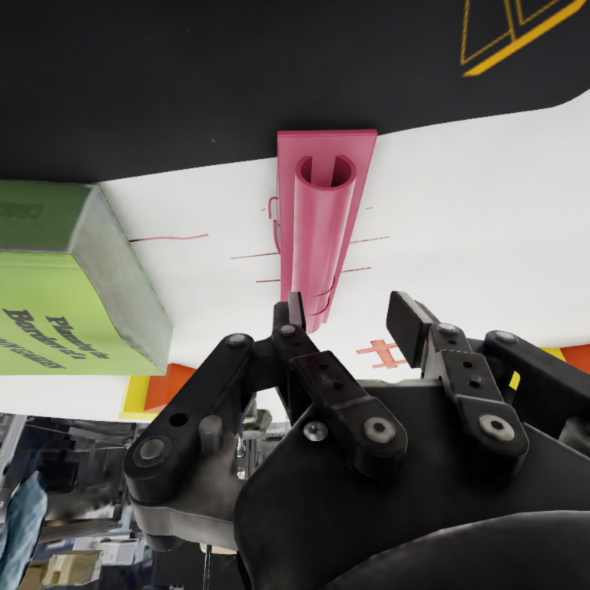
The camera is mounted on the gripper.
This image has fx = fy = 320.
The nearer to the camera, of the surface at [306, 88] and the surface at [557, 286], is the surface at [306, 88].
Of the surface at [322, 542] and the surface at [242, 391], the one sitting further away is the surface at [242, 391].
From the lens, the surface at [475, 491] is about 6 centimeters away.
